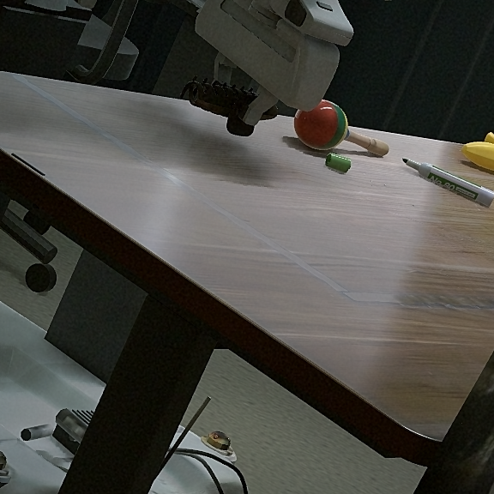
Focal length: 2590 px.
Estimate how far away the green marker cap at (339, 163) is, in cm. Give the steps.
True size ≈ 3.0 cm
Endpoints: (325, 159), (350, 166)
Size in the image = √((350 − 325)² + (166 − 159)²) = 26 px
Depth = focal length × true size ÷ size in the image = 2590 × 3.0 ÷ 26 = 298.8 cm
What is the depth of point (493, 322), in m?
2.552
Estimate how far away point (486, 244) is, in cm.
287.2
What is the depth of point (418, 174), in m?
3.072
